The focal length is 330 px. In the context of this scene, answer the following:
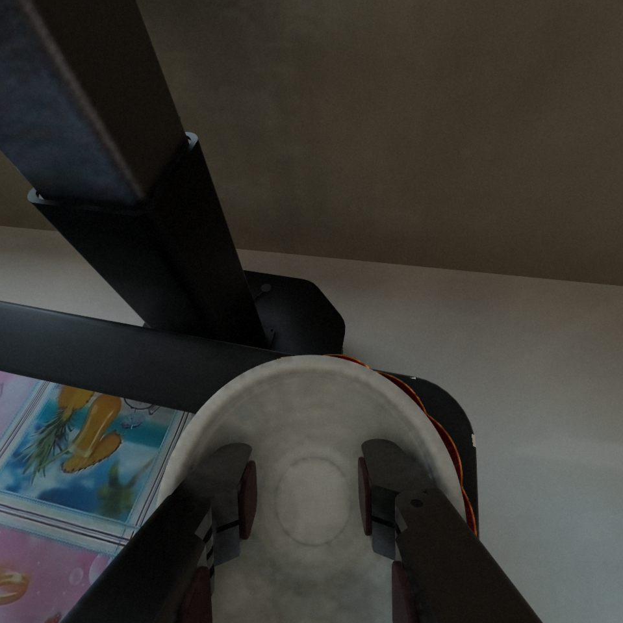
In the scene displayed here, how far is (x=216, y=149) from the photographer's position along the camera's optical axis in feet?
3.173

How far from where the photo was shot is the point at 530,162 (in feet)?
2.797

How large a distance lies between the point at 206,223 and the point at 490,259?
1068 mm

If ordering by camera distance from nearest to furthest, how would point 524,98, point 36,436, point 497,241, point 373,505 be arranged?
1. point 373,505
2. point 36,436
3. point 524,98
4. point 497,241

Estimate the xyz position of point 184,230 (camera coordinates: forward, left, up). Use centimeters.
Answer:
(38.4, 14.9, 9.4)

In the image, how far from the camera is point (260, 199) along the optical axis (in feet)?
3.611

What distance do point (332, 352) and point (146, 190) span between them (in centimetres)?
56.8

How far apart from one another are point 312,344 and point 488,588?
72.1cm

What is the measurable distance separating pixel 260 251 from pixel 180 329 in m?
0.834

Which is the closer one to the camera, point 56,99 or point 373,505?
point 373,505

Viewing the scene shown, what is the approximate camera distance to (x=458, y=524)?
123 mm

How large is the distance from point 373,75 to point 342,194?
338 millimetres

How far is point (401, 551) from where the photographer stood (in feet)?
0.367

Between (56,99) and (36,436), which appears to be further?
(36,436)

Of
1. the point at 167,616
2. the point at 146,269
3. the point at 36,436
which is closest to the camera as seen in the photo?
the point at 167,616

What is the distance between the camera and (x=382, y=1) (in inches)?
24.95

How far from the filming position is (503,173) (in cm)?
88.9

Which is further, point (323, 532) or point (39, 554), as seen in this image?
point (39, 554)

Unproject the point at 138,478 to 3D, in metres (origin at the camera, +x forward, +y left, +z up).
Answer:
(0.278, 0.145, -0.140)

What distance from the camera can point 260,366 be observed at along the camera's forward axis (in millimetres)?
200

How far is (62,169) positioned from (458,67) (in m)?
0.781

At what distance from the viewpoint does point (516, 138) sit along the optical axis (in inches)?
31.85

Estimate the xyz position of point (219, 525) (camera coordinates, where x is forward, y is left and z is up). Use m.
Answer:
(0.148, 0.041, -0.096)
